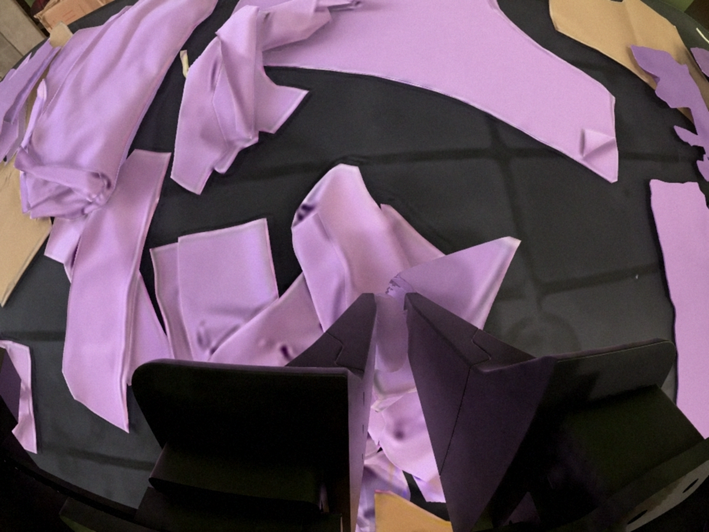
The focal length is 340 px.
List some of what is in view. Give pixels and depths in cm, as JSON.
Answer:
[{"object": "long purple strip", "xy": [111, 246], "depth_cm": 17.2}, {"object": "ragged purple scrap", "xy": [678, 86], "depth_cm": 17.6}, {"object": "crumpled purple offcut", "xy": [221, 129], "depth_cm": 18.3}]

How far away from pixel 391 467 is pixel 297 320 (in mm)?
91

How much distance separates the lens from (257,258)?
0.563 feet

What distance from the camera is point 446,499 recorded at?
66 millimetres

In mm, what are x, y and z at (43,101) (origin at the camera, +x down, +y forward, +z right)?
(-146, 181, -276)

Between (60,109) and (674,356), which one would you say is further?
(60,109)

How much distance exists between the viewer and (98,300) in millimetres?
167

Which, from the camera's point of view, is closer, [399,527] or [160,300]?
[399,527]

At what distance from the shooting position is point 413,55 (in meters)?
0.195

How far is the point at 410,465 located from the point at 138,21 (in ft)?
1.209

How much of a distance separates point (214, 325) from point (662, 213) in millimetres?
306

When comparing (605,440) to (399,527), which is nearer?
(605,440)

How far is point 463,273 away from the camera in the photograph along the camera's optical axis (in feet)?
0.336

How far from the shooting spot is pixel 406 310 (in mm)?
102

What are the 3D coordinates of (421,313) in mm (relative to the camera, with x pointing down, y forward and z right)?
(12, 87, 18)

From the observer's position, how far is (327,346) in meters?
0.067

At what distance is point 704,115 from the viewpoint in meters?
0.173

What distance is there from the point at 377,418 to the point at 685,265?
0.244 m
